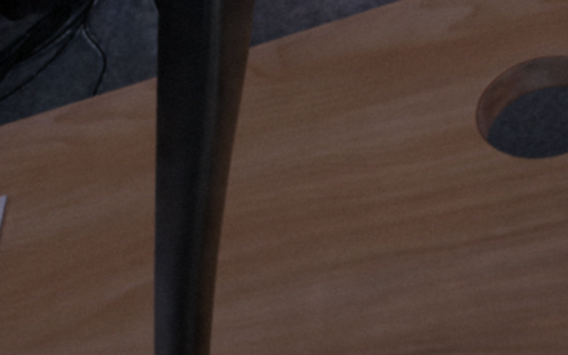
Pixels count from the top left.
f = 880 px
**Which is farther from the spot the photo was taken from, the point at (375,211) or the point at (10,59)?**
the point at (10,59)

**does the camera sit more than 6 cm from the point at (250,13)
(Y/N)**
Y

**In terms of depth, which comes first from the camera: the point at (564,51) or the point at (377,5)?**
the point at (564,51)

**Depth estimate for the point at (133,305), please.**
~35.7 cm

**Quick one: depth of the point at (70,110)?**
~45.3 cm

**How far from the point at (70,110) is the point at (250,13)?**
~37.3 cm

